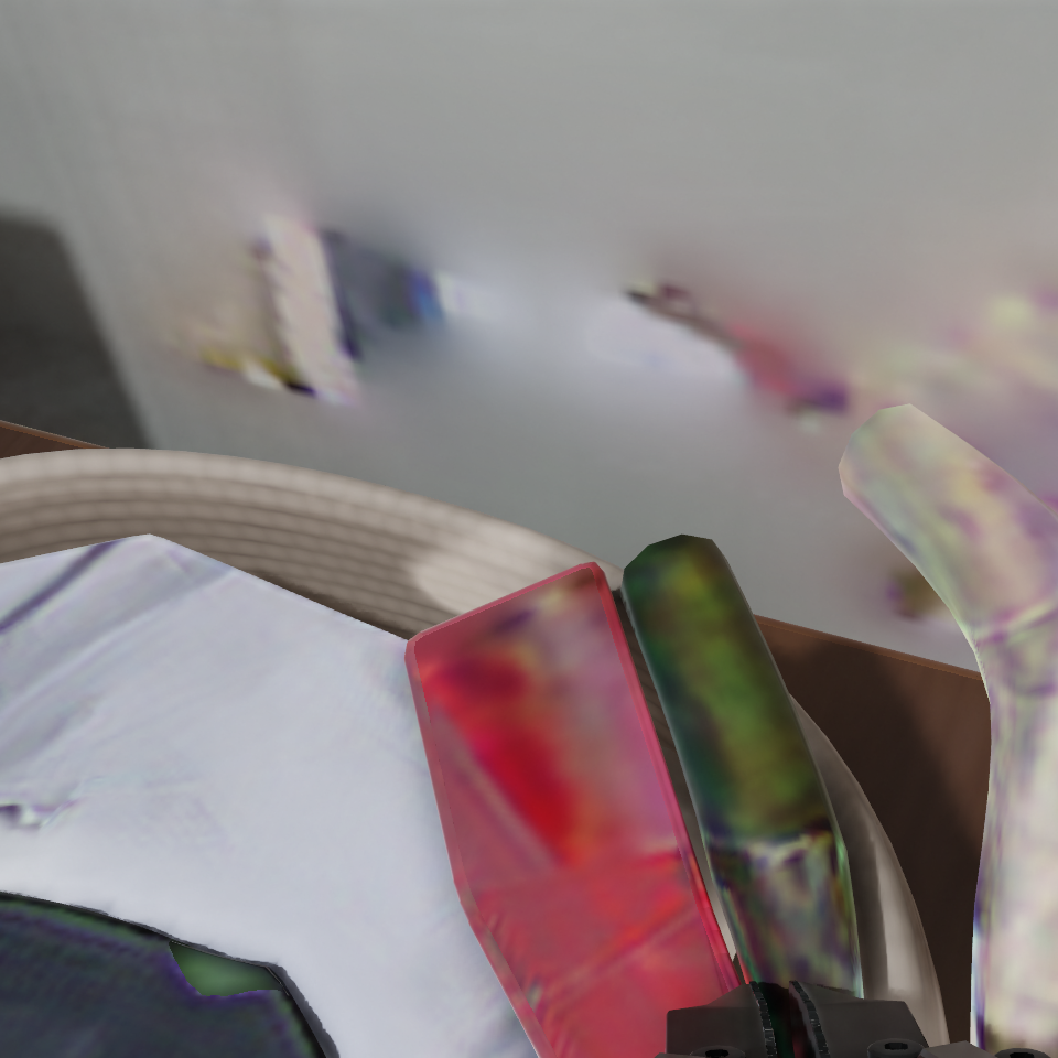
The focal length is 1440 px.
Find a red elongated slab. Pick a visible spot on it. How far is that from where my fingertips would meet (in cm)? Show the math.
Where the fingertips would meet: at (771, 999), depth ≈ 22.3 cm
Red elongated slab: at (510, 730), depth ≈ 25.7 cm
Forward = object depth - fingertip depth = 25.7 - 22.3 = 3.4 cm
Right of the fingertips ≈ -4.4 cm
Down from the fingertips ≈ -3.7 cm
Straight-line distance = sqrt(forward^2 + right^2 + down^2) = sqrt(3.4^2 + (-4.4)^2 + (-3.7)^2) = 6.7 cm
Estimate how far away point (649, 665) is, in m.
0.27
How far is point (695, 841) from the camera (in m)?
0.28
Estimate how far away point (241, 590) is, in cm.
29.7
